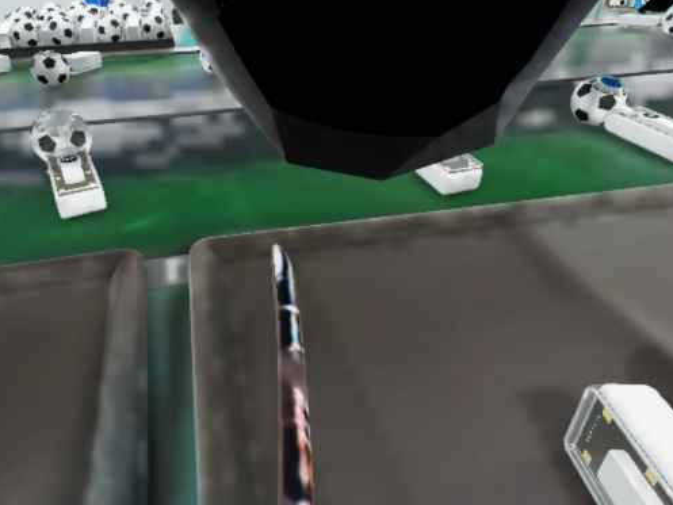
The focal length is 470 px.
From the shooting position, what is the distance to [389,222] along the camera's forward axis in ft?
1.285

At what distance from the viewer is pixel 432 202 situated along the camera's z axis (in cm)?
47.1

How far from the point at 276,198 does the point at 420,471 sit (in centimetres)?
29.5

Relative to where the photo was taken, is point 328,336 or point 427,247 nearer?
point 328,336

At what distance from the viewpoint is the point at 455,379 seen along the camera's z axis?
28.0 centimetres

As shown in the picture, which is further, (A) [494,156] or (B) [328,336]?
(A) [494,156]

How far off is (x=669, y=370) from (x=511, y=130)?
0.416m

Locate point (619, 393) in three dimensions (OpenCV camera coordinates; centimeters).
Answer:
(12.0, 5.9, 22.6)

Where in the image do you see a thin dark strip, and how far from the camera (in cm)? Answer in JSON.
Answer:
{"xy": [294, 485], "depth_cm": 11.1}

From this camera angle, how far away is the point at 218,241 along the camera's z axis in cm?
35.5

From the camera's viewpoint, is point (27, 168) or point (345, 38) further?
point (27, 168)

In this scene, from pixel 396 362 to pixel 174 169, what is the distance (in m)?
0.348

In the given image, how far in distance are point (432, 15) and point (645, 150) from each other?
0.685 meters

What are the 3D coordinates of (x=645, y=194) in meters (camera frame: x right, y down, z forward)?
(0.274, -0.055, 0.456)

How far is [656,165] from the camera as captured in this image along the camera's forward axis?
1.852 ft

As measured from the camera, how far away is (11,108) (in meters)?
0.657

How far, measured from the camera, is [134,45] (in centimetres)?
94.1

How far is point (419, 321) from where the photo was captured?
316 millimetres
